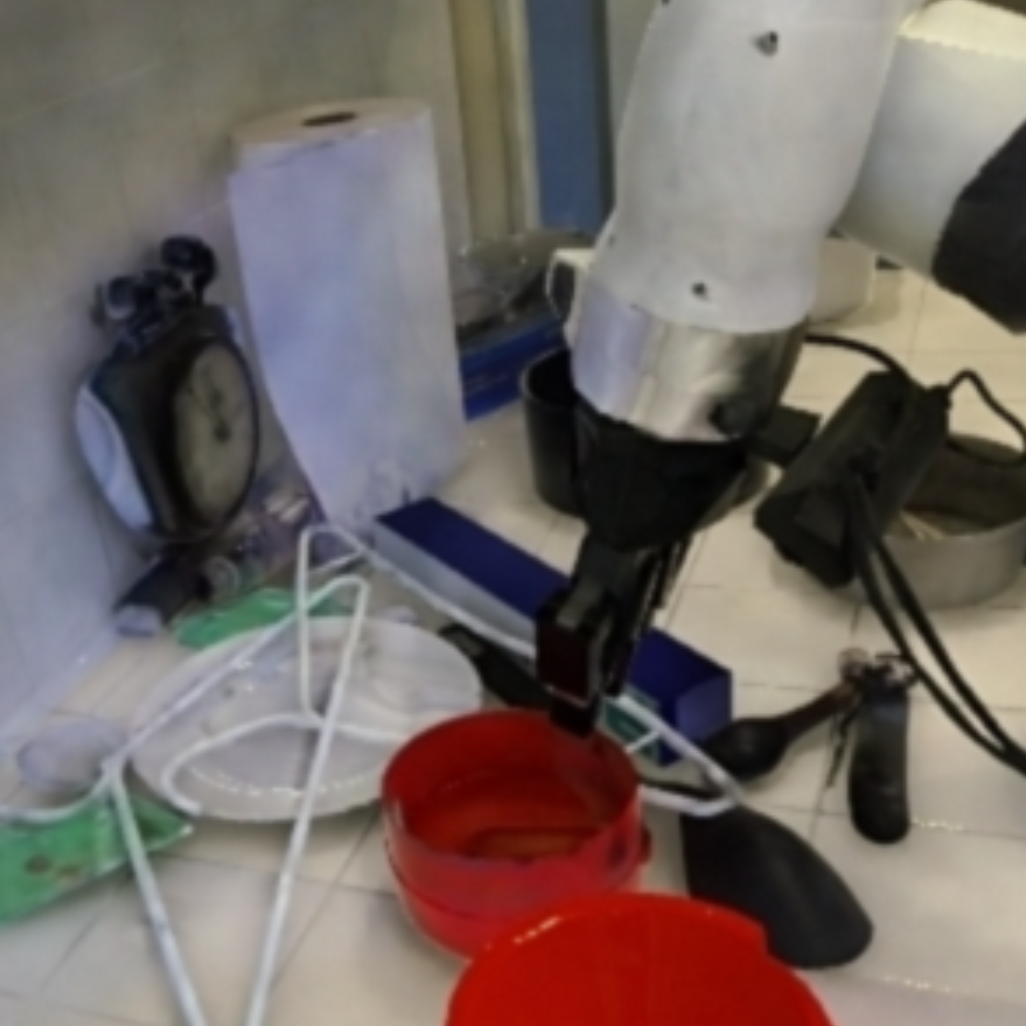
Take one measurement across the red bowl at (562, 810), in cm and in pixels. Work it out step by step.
True size ≈ 12.3 cm
Edges: (392, 868), (635, 767)
Size in the image = √((635 - 392)² + (868 - 767)²) = 263 px
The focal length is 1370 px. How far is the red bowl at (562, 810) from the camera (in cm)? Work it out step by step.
Distance from the camera = focal length × true size / size in the image = 1370 × 12.3 / 263 = 64.1 cm
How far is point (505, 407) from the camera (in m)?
1.236
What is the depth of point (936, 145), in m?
0.489
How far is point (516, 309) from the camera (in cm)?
143.3
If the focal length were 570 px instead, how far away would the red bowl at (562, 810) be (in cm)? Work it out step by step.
Distance from the camera = focal length × true size / size in the image = 570 × 12.3 / 263 = 26.7 cm
